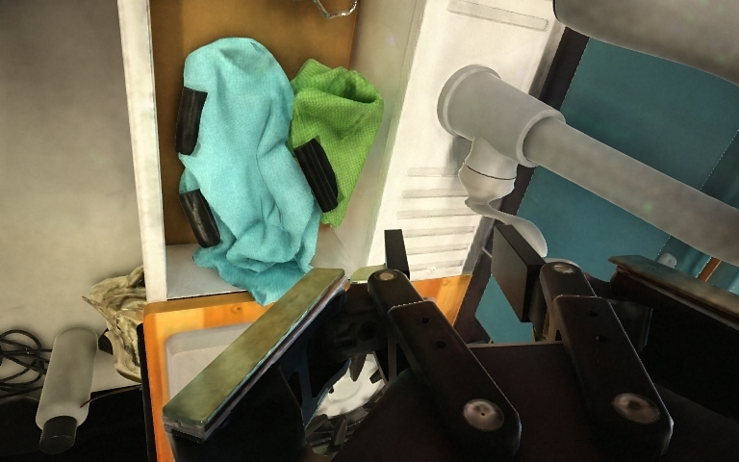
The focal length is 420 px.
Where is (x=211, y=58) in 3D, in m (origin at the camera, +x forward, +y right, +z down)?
(0.282, -0.107, -0.117)

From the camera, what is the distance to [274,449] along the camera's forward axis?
72mm

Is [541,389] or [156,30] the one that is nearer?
[541,389]

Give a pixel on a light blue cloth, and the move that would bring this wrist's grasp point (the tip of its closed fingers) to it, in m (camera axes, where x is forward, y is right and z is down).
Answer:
[275,214], offset (0.140, -0.101, -0.019)

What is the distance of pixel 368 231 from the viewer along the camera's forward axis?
33.6 centimetres

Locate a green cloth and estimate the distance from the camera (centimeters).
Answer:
(338,109), 26.2 centimeters

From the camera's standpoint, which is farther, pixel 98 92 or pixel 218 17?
pixel 98 92

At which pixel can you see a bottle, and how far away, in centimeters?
[54,407], 73.4 centimeters

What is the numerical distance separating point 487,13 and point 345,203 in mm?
155

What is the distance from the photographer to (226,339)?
0.31m

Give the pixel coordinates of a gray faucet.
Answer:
[568, 143]

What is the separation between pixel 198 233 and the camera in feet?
1.10

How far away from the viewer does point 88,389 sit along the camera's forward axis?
0.80 metres

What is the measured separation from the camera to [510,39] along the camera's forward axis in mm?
282

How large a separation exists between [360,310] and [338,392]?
295mm

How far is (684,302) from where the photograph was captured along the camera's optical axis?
0.10 meters

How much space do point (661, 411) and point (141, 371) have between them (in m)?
0.41

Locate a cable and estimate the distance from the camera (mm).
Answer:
(26, 351), 860 mm

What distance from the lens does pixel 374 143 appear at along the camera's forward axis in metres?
0.32

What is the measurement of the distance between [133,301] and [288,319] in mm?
851

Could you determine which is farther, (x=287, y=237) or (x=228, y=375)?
(x=287, y=237)

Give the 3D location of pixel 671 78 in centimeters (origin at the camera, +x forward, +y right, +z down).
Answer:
(20.2, 14.7, -7.4)
